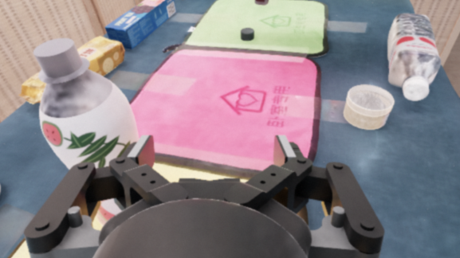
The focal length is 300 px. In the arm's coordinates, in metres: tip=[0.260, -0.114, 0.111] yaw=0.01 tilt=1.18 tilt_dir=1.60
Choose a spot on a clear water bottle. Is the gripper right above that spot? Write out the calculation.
Clear water bottle: at (410, 59)
Going straight down, the gripper lands at: (225, 235)
Offset right in the picture ~ 0.279 m
Offset up in the picture ~ 0.237 m
Picture right, in the arm's axes = (cos(yaw), sin(yaw)) = (cos(0.01), sin(0.01)) = (1.000, 0.010)
Picture up, in the arm's axes = (-sin(yaw), cos(yaw)) = (-0.010, 1.000)
Move = offset right * picture right + offset up * picture up = 0.279 * (1.000, 0.010) + 0.237 * (-0.010, 1.000) = (0.277, 0.240) m
Target = tip + move = (0.260, -0.114) + (0.277, 0.240) = (0.537, 0.126) m
Length of the move = sqrt(0.277**2 + 0.240**2) = 0.367 m
Lined up (within 0.02 m)? 0.367 >= 0.02, so no
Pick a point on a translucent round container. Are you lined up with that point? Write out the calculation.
Translucent round container: at (379, 123)
Going straight down, the gripper lands at: (225, 235)
Offset right in the picture ~ 0.212 m
Offset up in the picture ~ 0.149 m
Picture right, in the arm's axes = (cos(yaw), sin(yaw)) = (cos(0.01), sin(0.01)) = (1.000, 0.010)
Picture up, in the arm's axes = (-sin(yaw), cos(yaw)) = (-0.010, 1.000)
Move = offset right * picture right + offset up * picture up = 0.212 * (1.000, 0.010) + 0.149 * (-0.010, 1.000) = (0.211, 0.151) m
Target = tip + move = (0.260, -0.114) + (0.211, 0.151) = (0.471, 0.037) m
Length of the move = sqrt(0.211**2 + 0.151**2) = 0.259 m
Lined up (within 0.02 m)? 0.259 >= 0.02, so no
